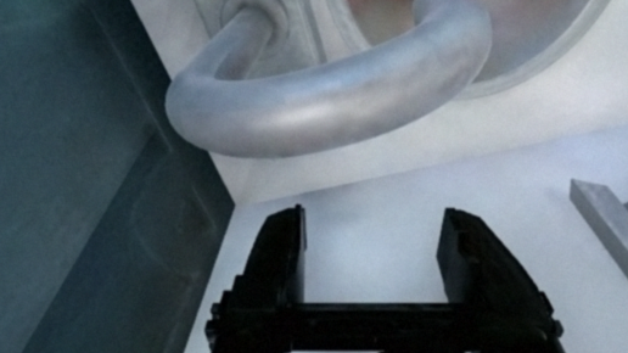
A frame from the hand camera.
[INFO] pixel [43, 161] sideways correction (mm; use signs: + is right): -165
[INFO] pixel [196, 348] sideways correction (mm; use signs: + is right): -85
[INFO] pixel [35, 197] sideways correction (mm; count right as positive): -161
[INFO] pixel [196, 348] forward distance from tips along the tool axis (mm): 5
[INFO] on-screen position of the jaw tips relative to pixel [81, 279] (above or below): above
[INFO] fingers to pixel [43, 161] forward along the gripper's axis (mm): 62
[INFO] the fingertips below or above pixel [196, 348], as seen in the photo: above
